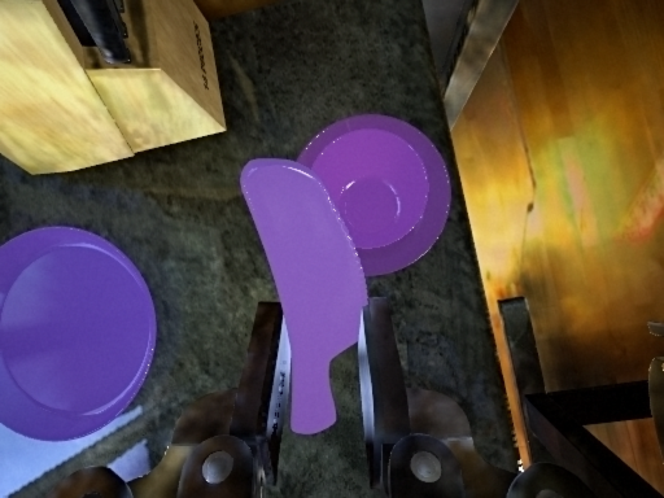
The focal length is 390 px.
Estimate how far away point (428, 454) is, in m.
0.066
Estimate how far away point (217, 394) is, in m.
0.082
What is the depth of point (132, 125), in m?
0.303
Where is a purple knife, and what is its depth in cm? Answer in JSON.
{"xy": [288, 234], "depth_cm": 7.0}
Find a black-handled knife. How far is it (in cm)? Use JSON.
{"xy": [104, 20], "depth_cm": 19.5}
